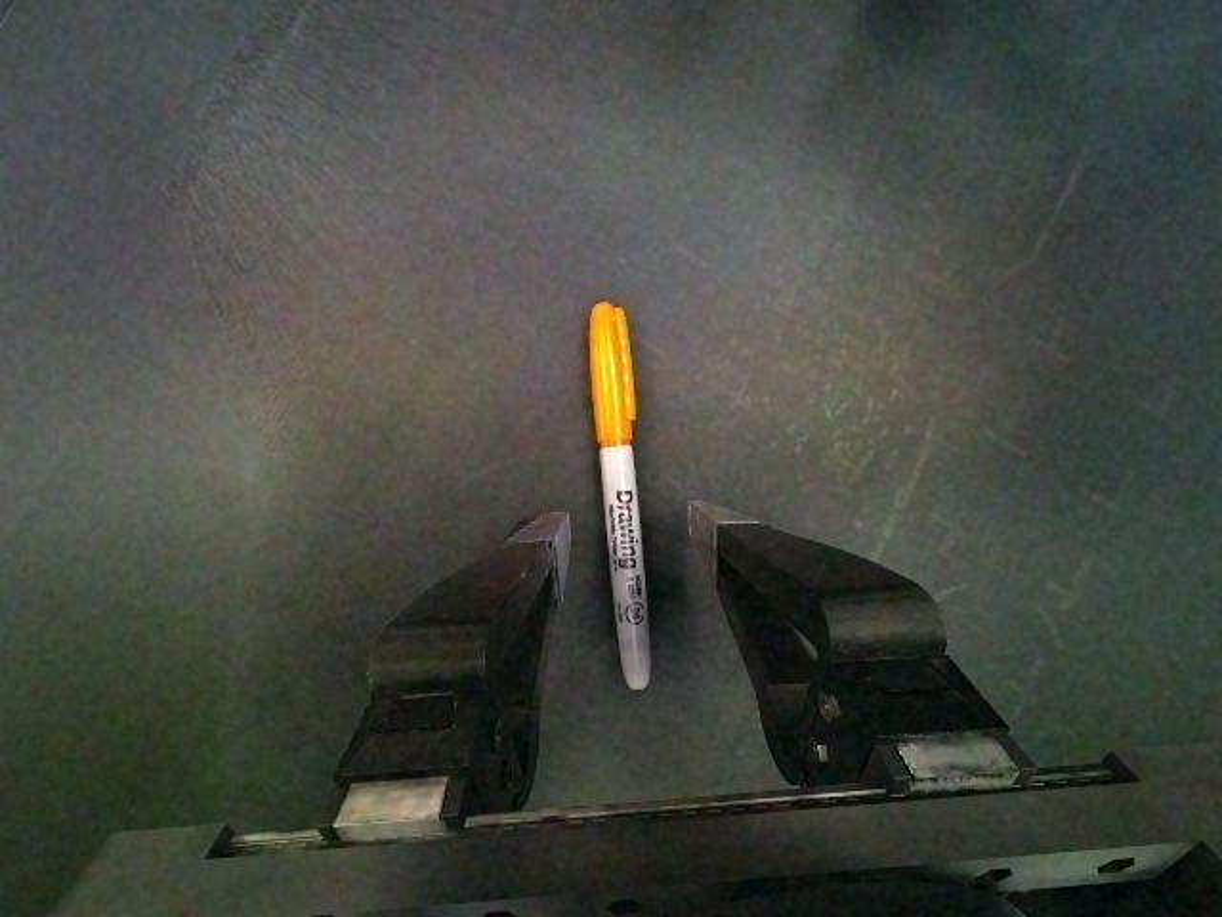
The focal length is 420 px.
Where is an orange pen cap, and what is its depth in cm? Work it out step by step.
Location: (615, 341)
Edge pixels: (606, 303), (617, 439)
Apparent span = √((617 - 606)² + (439 - 303)²) = 136 px
True span ≈ 4.9 cm
Depth = focal length × true span / apparent span = 420 × 4.9 / 136 = 15.1 cm
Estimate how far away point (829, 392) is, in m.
0.16
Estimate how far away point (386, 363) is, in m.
0.16
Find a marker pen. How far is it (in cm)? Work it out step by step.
Location: (615, 511)
Edge pixels: (615, 439), (638, 689)
Apparent span = √((638 - 615)² + (689 - 439)²) = 251 px
True span ≈ 8.7 cm
Depth = focal length × true span / apparent span = 420 × 8.7 / 251 = 14.6 cm
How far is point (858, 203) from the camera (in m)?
0.17
